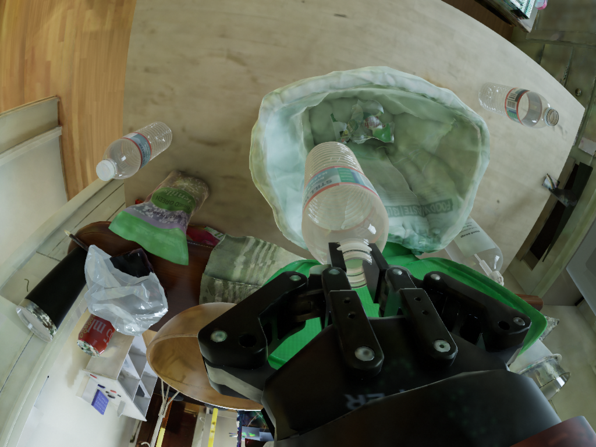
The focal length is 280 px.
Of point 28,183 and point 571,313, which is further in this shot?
point 28,183

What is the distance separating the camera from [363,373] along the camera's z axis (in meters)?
0.067

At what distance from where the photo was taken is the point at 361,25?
378 mm

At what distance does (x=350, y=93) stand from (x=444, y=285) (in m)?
0.392

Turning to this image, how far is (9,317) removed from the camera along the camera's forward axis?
0.308 m

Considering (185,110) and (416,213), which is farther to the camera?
(185,110)

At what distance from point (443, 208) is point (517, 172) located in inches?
15.40

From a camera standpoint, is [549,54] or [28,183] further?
[28,183]

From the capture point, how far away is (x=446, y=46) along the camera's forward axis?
383 millimetres

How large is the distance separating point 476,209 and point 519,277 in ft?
2.232

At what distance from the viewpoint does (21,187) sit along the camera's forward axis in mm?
1033

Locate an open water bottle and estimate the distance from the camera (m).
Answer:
[337, 217], 0.168 m

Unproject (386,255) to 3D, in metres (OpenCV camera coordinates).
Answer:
(0.112, 0.041, 0.338)

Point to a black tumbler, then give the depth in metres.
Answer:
(42, 302), 0.303 metres

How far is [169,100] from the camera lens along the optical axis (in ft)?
1.455

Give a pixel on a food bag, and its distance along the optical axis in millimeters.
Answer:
(155, 218), 389 millimeters

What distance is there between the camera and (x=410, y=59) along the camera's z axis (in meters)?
0.404

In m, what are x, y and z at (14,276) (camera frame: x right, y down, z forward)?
(-0.658, 0.122, 0.393)

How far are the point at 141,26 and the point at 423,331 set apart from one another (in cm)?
58.8

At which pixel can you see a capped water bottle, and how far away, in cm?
[149,140], 39.3 cm

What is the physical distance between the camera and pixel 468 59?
1.283 ft
